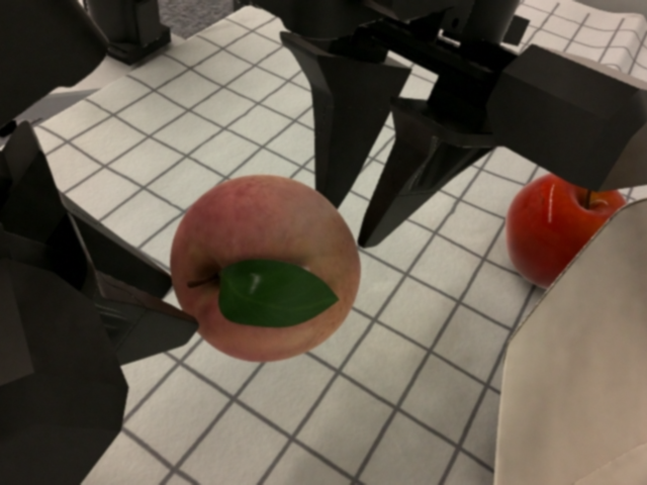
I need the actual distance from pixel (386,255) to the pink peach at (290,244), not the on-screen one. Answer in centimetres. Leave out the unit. 20.9
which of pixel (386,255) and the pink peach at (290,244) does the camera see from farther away pixel (386,255)
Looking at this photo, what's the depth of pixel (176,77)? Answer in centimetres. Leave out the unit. 51.6
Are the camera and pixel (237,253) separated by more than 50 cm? no
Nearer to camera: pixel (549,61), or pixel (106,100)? pixel (549,61)
